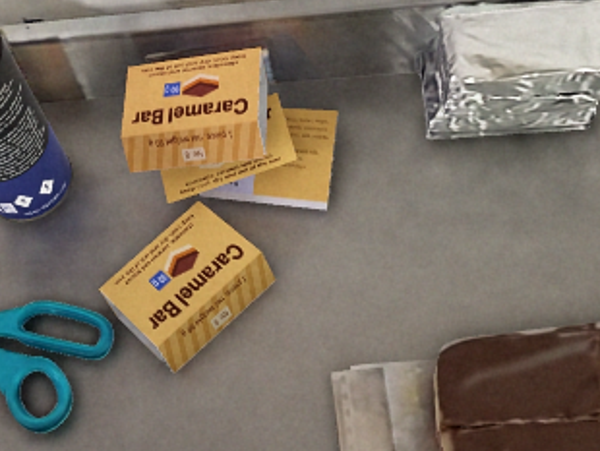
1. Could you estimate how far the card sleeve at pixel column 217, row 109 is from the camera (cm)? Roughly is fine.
58 cm
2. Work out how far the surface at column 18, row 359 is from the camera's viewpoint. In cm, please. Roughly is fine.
59 cm
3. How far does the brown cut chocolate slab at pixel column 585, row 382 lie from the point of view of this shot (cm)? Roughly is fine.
56 cm
